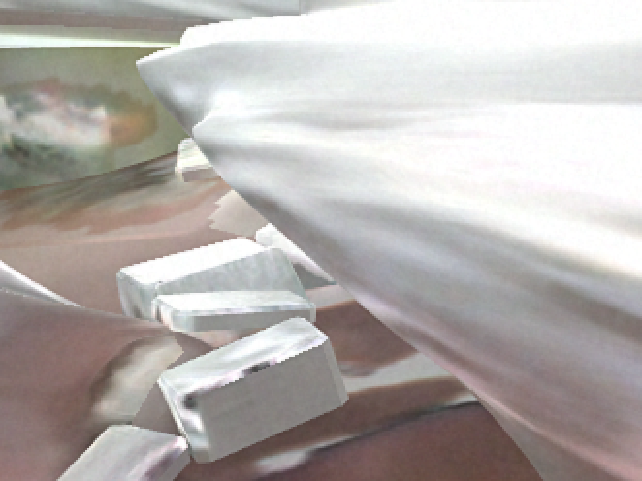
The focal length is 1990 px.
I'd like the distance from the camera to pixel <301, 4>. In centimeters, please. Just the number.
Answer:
32.9
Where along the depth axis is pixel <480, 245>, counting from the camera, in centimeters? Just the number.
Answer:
23.0
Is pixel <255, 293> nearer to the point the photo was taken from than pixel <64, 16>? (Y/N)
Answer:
Y
